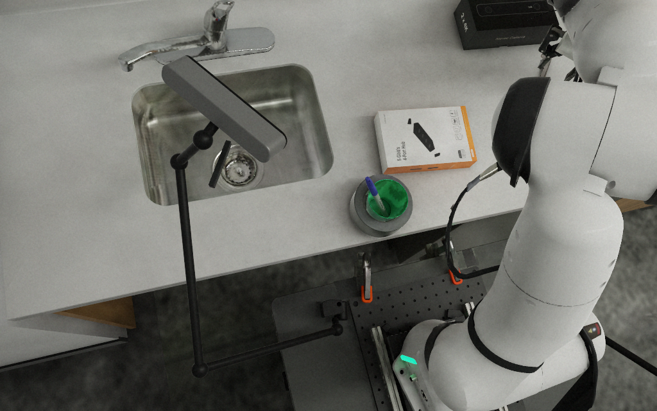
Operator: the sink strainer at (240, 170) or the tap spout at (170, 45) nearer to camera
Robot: the tap spout
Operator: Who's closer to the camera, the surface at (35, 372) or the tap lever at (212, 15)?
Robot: the tap lever at (212, 15)
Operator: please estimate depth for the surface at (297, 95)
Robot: approximately 1.237m
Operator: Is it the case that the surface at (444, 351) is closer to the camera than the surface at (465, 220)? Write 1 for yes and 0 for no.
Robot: 1
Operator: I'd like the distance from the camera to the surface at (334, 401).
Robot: approximately 1.031m
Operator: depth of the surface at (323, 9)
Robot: approximately 1.151m
